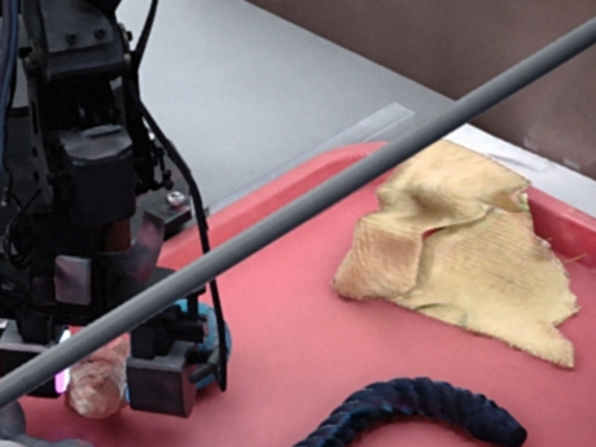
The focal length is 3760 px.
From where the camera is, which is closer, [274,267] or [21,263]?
[21,263]

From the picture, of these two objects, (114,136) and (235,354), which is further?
(235,354)

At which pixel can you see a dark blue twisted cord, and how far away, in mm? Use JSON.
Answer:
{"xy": [380, 398], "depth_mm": 1671}

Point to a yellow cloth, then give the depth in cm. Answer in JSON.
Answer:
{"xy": [459, 276], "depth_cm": 176.0}

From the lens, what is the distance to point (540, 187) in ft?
6.080

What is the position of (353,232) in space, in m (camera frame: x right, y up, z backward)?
(0.026, -0.004, -1.808)

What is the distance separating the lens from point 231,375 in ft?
5.609

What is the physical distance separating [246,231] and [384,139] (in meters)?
0.564

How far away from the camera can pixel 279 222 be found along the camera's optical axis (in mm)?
1328

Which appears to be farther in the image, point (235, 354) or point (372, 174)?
point (235, 354)

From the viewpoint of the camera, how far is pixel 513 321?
174.2 centimetres

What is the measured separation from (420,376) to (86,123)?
0.214m

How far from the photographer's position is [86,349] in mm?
1267

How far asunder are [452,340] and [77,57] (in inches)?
10.74

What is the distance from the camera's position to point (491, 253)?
1768 millimetres

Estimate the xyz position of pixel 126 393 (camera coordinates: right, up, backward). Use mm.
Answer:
(-76, -75, -1655)

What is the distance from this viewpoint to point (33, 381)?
1.251 metres

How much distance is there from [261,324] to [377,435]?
0.102 m

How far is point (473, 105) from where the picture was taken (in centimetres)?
139.5
